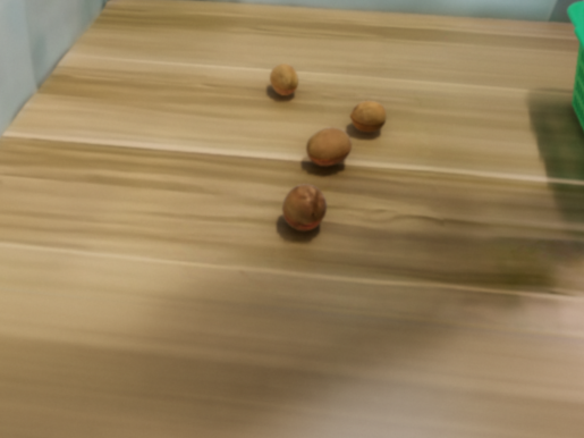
The distance from the camera to the brown walnut at pixel <373, 111> is 22.7in.
The distance from the camera to the surface at <296, 227> is 18.8in.
Of the two, the surface at <299, 201> and the surface at <287, 84>, the one nearest the camera is the surface at <299, 201>.
From the camera's viewpoint, the closer of the surface at <353, 118> and the surface at <320, 199> is the surface at <320, 199>.
